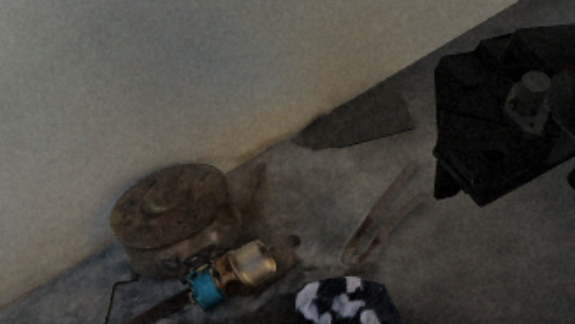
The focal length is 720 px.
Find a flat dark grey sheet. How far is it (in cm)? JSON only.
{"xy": [389, 108], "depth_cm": 100.7}
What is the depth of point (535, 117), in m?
0.204
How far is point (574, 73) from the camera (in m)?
0.256
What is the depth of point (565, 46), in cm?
27.7
